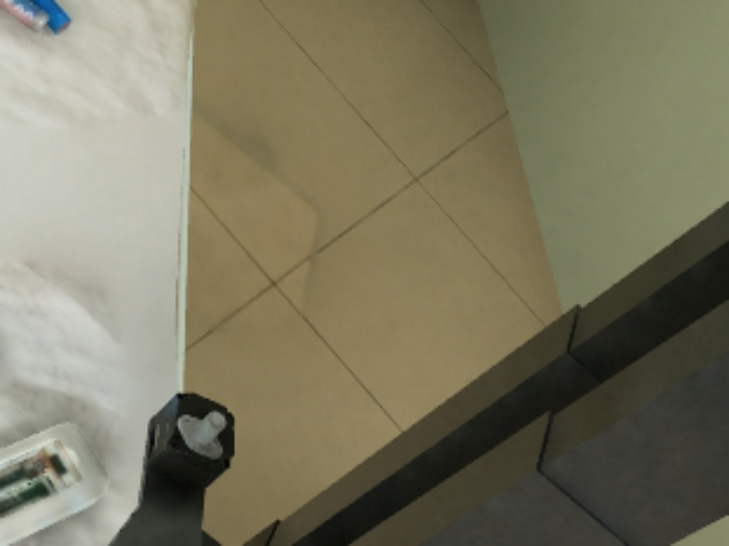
Query: Is it the case that the spot at [634, 240] is closer to the camera than the white remote at [55, 476]?
Result: no
Query: What's the 3D distance the spot at [615, 258] to the white remote at [55, 476]?
Result: ~1.93 m
Query: Find the depth of the spot at [402, 526].
Result: ~0.67 m
Query: Check which of the spot at [673, 106] and the spot at [573, 371] is farther from the camera.
Result: the spot at [673, 106]
Query: I'm wondering how far the spot at [547, 422] is from the spot at [711, 172].
Result: ~1.74 m
Query: Tell me the distance from the viewpoint to the spot at [547, 422].
Result: ~0.61 m
